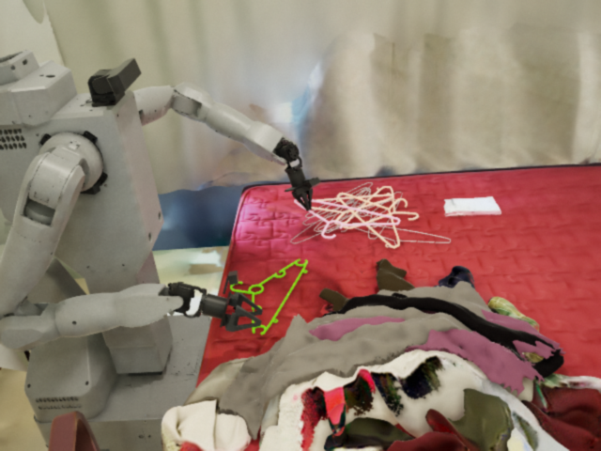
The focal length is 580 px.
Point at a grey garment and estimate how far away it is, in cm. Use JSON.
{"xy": [283, 358], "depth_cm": 145.7}
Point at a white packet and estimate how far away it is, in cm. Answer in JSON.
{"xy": [485, 206], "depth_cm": 227.8}
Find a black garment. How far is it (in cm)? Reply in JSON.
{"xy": [556, 361], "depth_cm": 144.5}
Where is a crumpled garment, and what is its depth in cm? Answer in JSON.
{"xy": [489, 424], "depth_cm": 126.8}
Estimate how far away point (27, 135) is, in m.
1.487
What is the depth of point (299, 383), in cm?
138.2
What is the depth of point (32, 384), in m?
1.770
